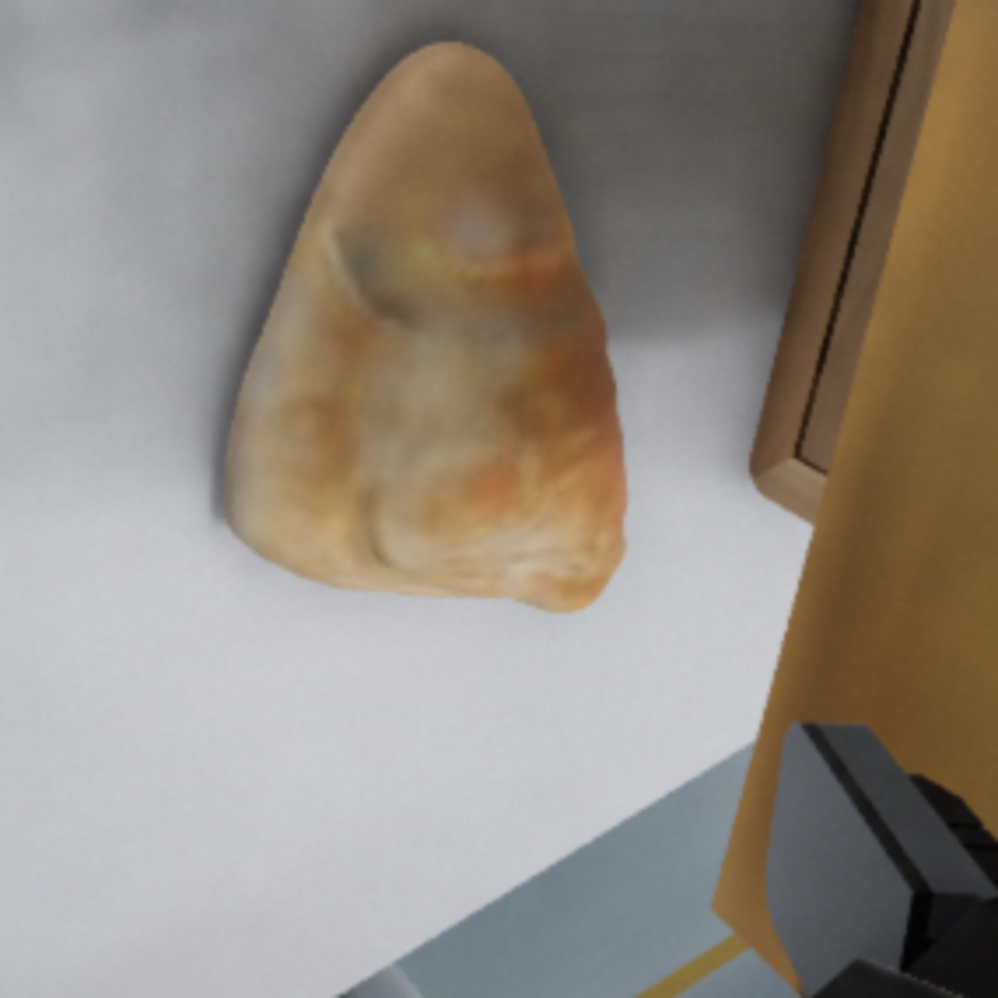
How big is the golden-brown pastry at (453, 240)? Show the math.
Actual size ≈ 12.3 cm
Edges: (416, 594), (474, 49)
Size in the image = √((474 - 416)² + (594 - 49)²) = 548 px
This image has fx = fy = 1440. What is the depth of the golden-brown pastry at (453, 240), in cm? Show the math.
Depth = focal length × actual size / size in the image = 1440 × 12.3 / 548 = 32.3 cm
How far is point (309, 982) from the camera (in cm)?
43.8
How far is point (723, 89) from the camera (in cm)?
35.1
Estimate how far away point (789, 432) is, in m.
0.406
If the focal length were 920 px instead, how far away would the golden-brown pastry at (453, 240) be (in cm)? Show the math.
Depth = focal length × actual size / size in the image = 920 × 12.3 / 548 = 20.6 cm
